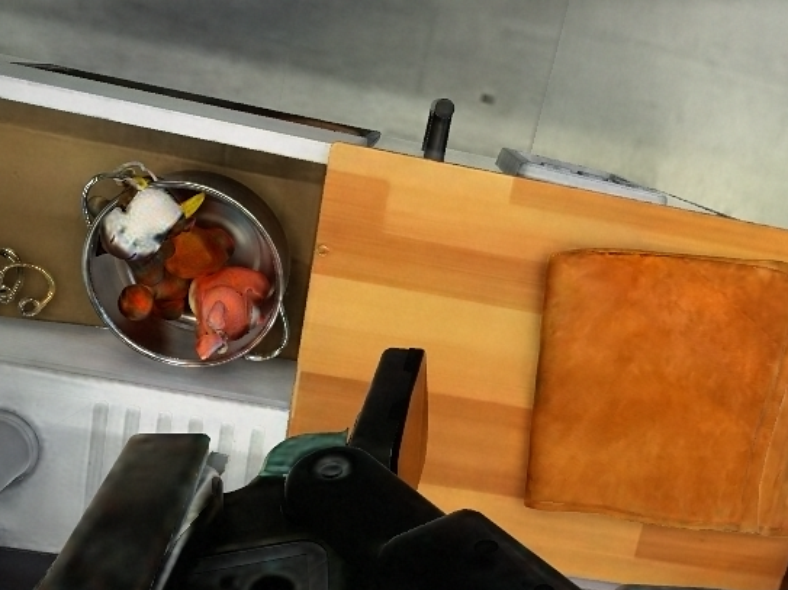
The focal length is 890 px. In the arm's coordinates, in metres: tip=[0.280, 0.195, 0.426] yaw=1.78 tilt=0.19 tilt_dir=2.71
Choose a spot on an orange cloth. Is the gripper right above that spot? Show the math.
Orange cloth: pixel (624, 392)
Where the gripper would land: (496, 186)
Gap right in the image ≈ 0.084 m
Gap up in the image ≈ -0.121 m
Image right, in the arm's axes = (cos(yaw), sin(yaw)) = (cos(1.78), sin(1.78)) = (-0.208, 0.978)
Image up, in the arm's axes = (-sin(yaw), cos(yaw)) = (-0.978, -0.208)
Move = gap right × image right + gap up × image up = 0.084 × (-0.208, 0.978) + (-0.121) × (-0.978, -0.208) = (0.101, 0.107) m
New position = tip + move = (0.280, 0.195) + (0.101, 0.107) = (0.381, 0.302) m
Length of the move = √(0.101² + 0.107²) = 0.147 m
Lined up (within 0.02 m)? 0.147 ≥ 0.02, so no
